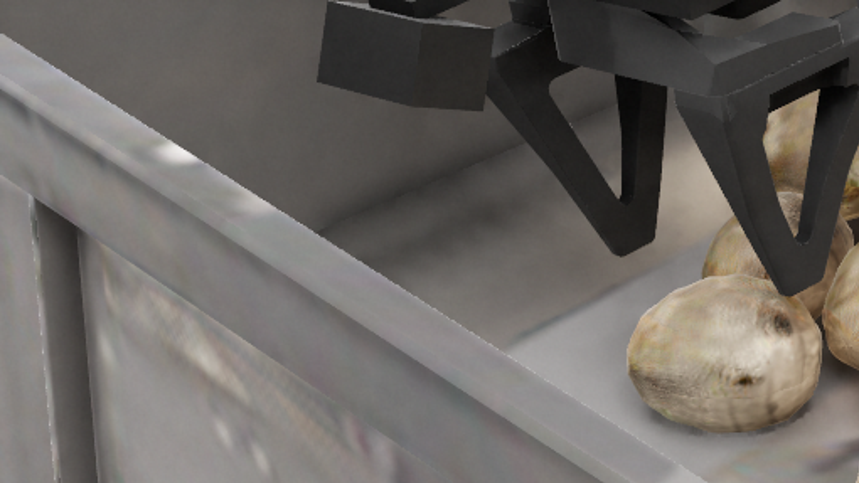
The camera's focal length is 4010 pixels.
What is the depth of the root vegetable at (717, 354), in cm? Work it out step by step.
Physical span ≈ 5.6 cm
Edge pixels: (626, 354), (821, 354)
Span in pixels = 821 - 626 = 195 px
Depth = focal length · physical span / span in pixels = 4010 · 5.6 / 195 = 115.2 cm
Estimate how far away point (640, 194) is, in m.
1.169
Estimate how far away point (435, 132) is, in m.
1.276
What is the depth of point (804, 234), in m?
1.117
